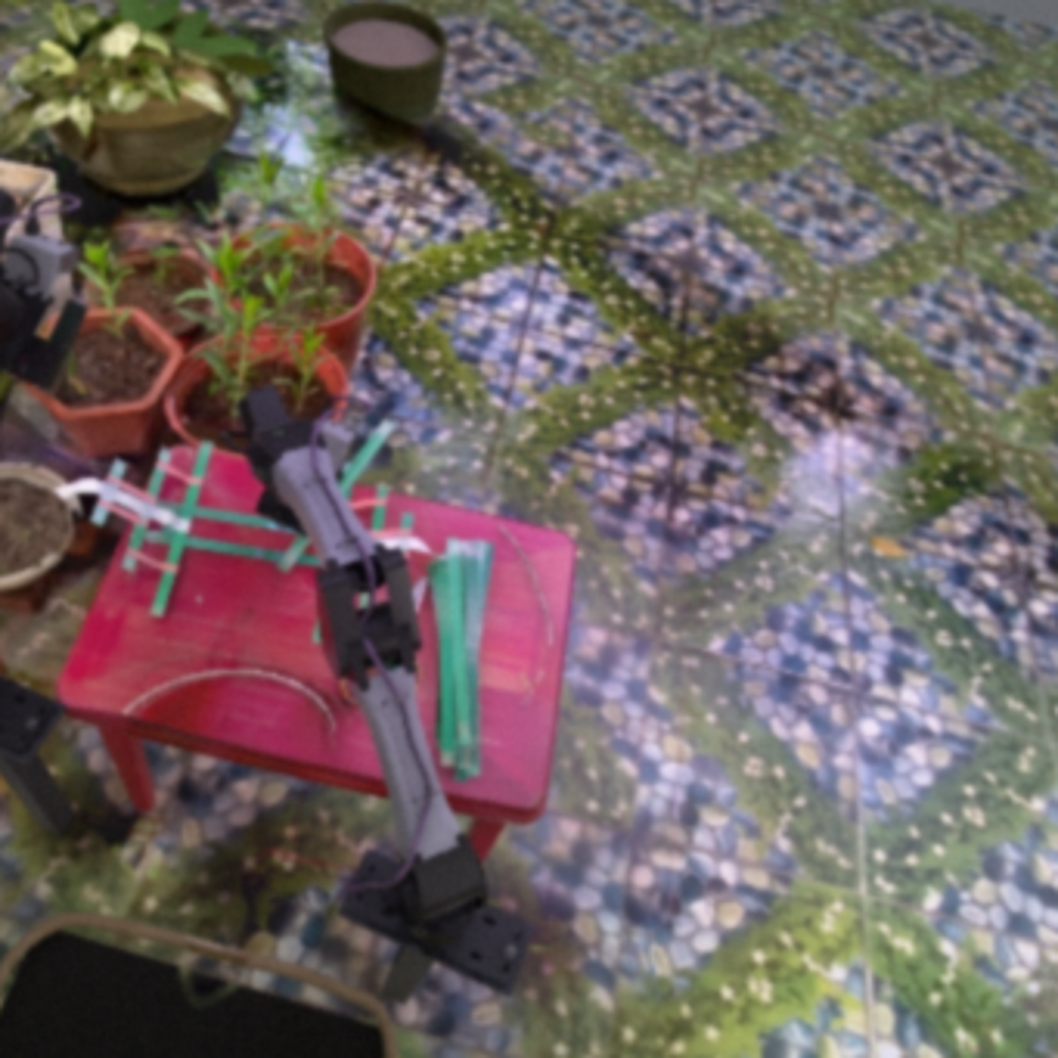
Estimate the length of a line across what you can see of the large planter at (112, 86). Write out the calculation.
Actual size ≈ 45.8 cm
Endpoints: (40, 42), (218, 151)
Apparent size = √((218 − 40)² + (151 − 42)²) = 209 px
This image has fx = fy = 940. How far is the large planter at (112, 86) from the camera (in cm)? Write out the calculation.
Depth = focal length × actual size / apparent size = 940 × 45.8 / 209 = 206.0 cm
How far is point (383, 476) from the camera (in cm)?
206.9
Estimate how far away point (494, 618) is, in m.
1.310
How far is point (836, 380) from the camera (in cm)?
240.7
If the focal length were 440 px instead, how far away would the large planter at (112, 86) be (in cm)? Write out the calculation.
Depth = focal length × actual size / apparent size = 440 × 45.8 / 209 = 96.4 cm
